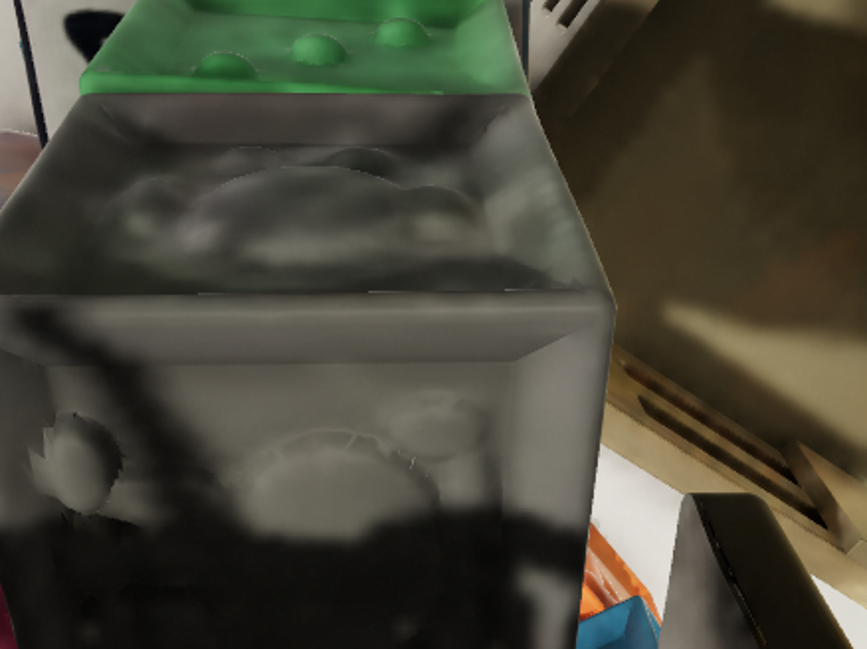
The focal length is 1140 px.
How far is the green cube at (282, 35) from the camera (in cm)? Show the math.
Physical size ≈ 5.4 cm
Edges: (111, 34), (514, 38)
Apparent size = √((514 − 111)² + (38 − 34)²) = 403 px
Distance = focal length × physical size ÷ apparent size = 1140 × 5.4 ÷ 403 = 15.3 cm
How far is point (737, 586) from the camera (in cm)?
8.9
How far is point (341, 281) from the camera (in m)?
0.101
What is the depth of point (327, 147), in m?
0.129
